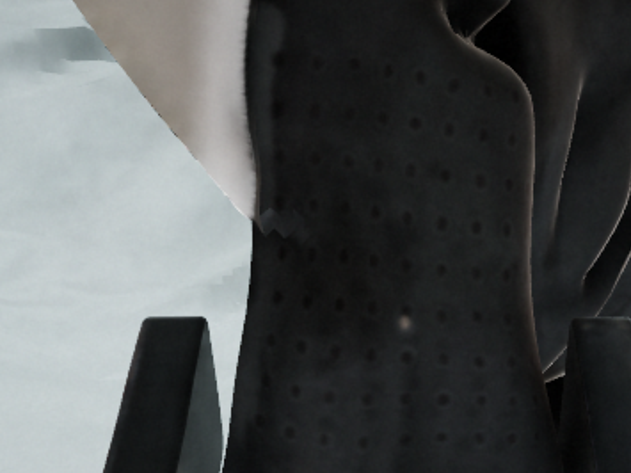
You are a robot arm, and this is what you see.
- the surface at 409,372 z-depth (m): 0.130
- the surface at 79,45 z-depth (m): 0.465
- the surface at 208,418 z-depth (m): 0.145
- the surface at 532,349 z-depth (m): 0.137
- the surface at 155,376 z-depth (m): 0.136
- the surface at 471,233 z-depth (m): 0.130
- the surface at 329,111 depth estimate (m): 0.129
